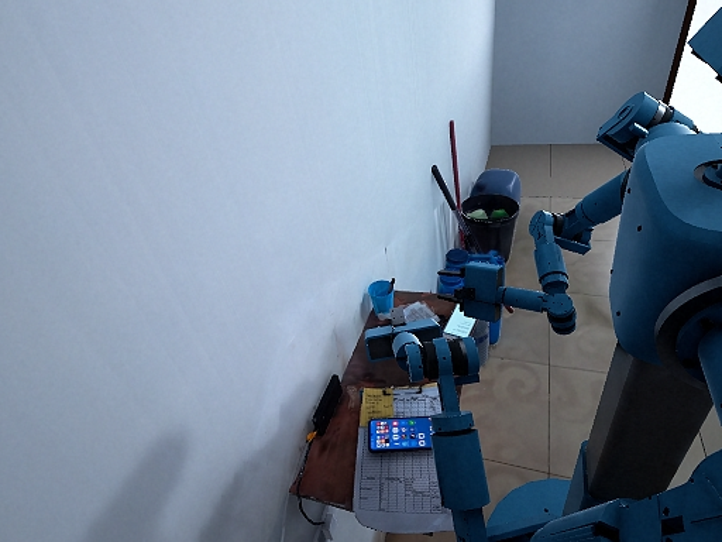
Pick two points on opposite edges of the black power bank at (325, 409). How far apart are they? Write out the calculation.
Physical size ≈ 13.1 cm
Endpoints: (317, 427), (339, 378)
Size in pixels = √((339 - 317)² + (427 - 378)²) = 54 px
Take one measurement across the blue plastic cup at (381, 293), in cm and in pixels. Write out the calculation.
Physical size ≈ 9.6 cm
Endpoints: (378, 280), (386, 313)
Size in pixels = √((386 - 378)² + (313 - 280)²) = 34 px
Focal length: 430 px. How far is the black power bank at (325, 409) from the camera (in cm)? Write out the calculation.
Distance = focal length × physical size / size in pixels = 430 × 13.1 / 54 = 104.3 cm
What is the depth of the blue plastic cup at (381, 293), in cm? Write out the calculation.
Distance = focal length × physical size / size in pixels = 430 × 9.6 / 34 = 121.4 cm
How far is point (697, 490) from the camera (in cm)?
34.1
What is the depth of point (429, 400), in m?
1.019
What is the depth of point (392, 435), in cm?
94.3
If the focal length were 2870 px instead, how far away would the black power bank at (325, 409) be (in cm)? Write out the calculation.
Distance = focal length × physical size / size in pixels = 2870 × 13.1 / 54 = 696.2 cm
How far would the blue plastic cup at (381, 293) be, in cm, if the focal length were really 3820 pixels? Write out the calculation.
Distance = focal length × physical size / size in pixels = 3820 × 9.6 / 34 = 1078.6 cm
